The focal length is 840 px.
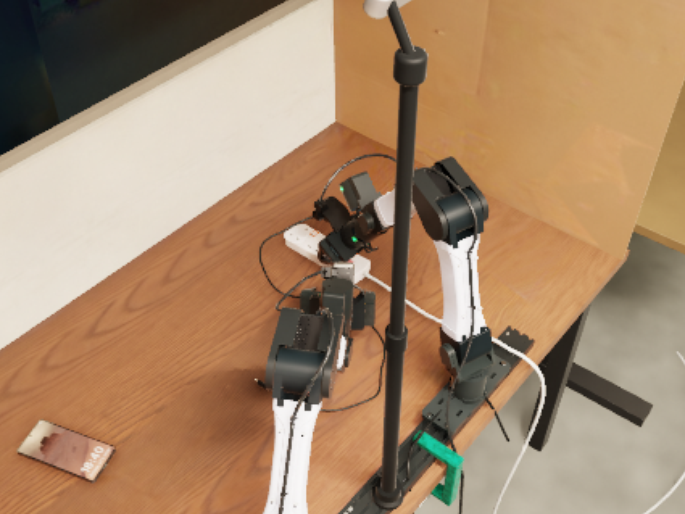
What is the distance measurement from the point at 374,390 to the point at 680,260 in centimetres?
177.1

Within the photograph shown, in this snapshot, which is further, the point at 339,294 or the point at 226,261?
the point at 226,261

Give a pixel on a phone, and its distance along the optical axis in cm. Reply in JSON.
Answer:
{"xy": [68, 456], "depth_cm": 146.3}

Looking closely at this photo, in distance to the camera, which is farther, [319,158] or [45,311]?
[319,158]

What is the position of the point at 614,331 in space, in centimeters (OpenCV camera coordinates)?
(87.4, 23.8, 269.1)

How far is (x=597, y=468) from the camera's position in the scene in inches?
91.50

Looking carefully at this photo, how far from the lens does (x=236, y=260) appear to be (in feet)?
6.038

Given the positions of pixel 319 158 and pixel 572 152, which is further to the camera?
pixel 319 158

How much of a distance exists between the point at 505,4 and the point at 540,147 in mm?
323

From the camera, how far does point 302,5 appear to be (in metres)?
1.933

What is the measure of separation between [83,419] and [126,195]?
1.547ft

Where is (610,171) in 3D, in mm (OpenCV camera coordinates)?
(558, -178, 1748)

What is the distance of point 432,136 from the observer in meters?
2.027

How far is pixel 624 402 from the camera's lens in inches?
96.28

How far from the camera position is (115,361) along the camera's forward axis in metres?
1.630

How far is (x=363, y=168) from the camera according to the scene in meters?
2.085

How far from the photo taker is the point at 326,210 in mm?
1711

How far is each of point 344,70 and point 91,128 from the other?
2.436 ft
